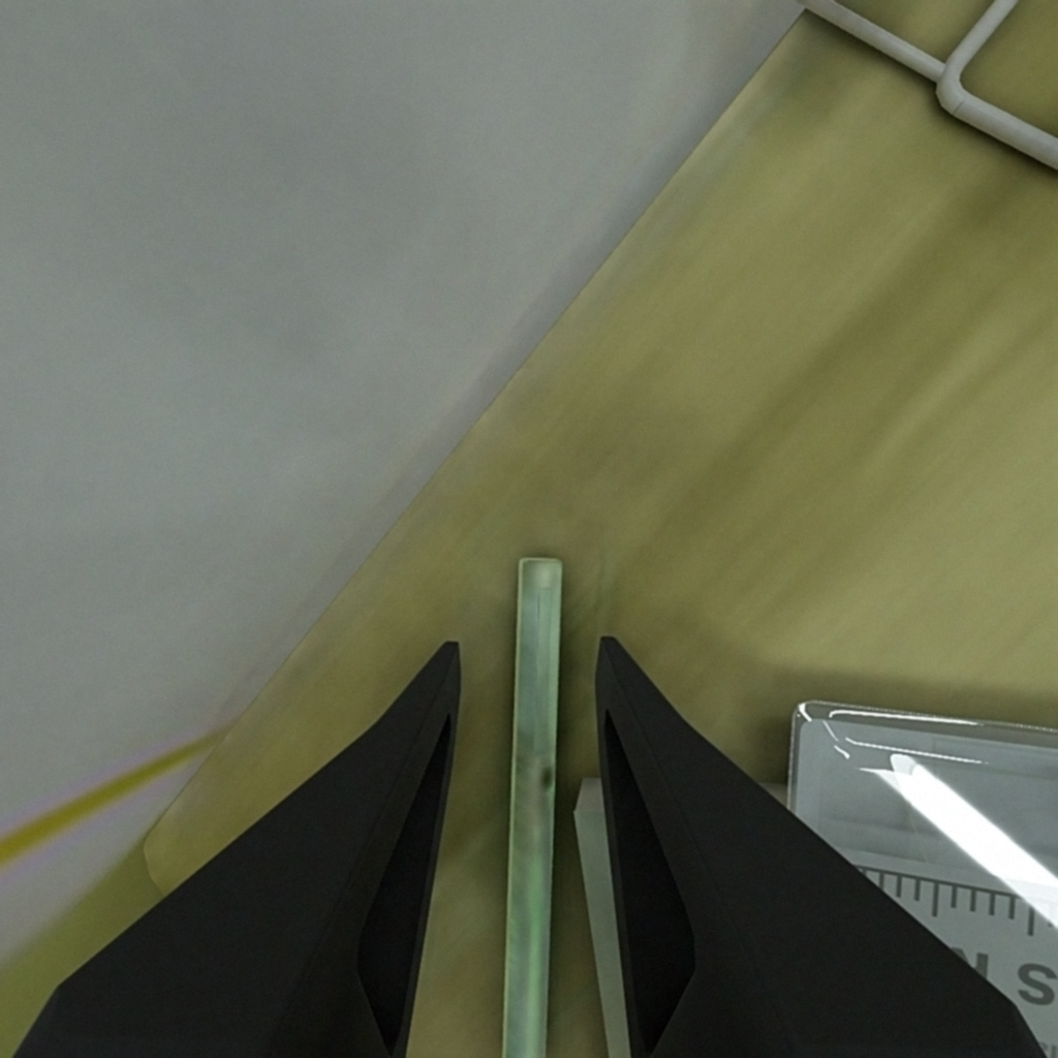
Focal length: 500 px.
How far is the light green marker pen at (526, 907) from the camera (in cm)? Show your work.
Physical size ≈ 1.2 cm
Opposite edges: (507, 907), (550, 909)
Size in the image = √((550 - 507)² + (909 - 907)²) = 43 px
Distance from the camera = focal length × physical size / size in the image = 500 × 1.2 / 43 = 14.0 cm
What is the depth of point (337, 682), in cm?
15.8
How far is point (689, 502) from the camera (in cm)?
13.4
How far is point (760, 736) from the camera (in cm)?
13.0
